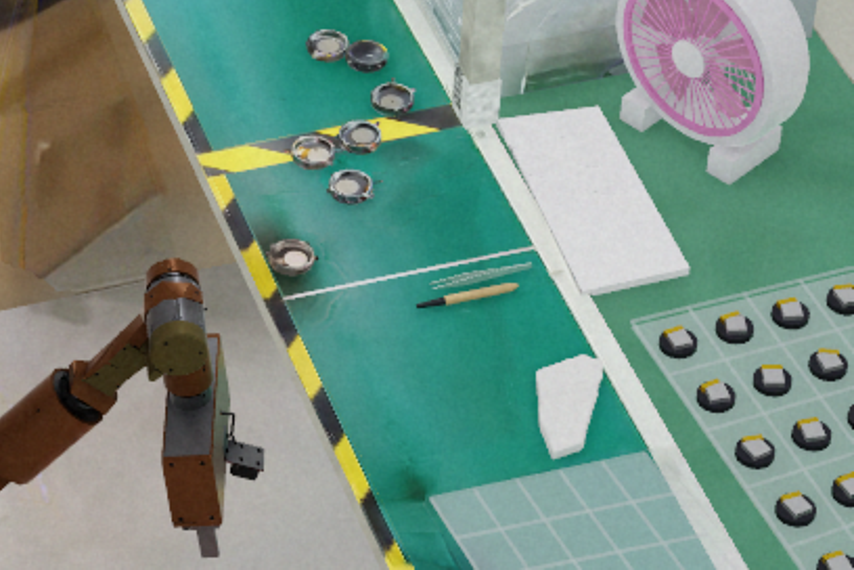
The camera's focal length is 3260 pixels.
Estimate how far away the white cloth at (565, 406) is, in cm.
331.9
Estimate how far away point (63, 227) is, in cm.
439.1
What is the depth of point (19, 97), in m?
4.24
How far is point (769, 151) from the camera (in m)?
3.58
